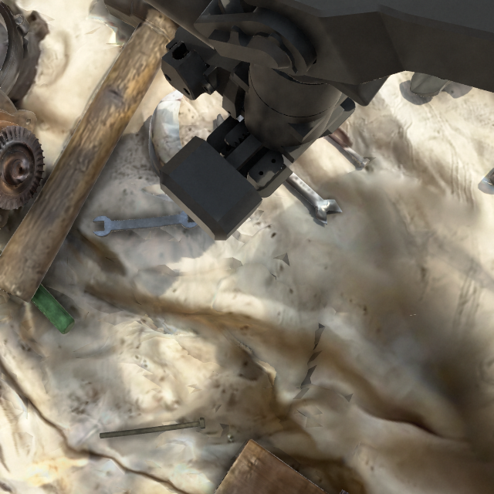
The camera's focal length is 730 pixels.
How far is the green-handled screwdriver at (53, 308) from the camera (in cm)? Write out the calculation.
Actual size ~ 1.4 cm
Edge pixels: (45, 316), (59, 303)
Apparent size = sqrt((59 - 45)**2 + (316 - 303)**2) = 19 px
Depth = focal length * actual size / apparent size = 730 * 1.4 / 19 = 53.8 cm
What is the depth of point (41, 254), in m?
0.556
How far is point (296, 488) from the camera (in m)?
0.537
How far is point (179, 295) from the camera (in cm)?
55.7
